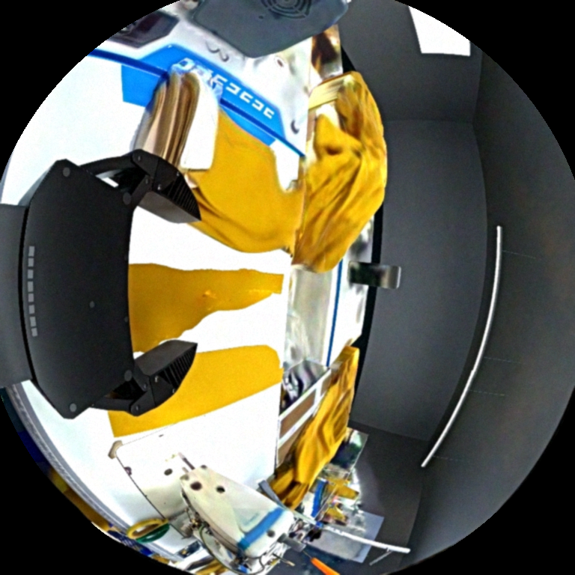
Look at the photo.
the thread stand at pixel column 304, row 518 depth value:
43.6 cm
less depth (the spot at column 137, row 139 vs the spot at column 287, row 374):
The spot at column 137, row 139
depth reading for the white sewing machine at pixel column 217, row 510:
14.5 cm
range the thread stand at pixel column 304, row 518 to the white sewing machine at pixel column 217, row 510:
65.3 cm
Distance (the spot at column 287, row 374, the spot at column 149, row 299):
65.6 cm
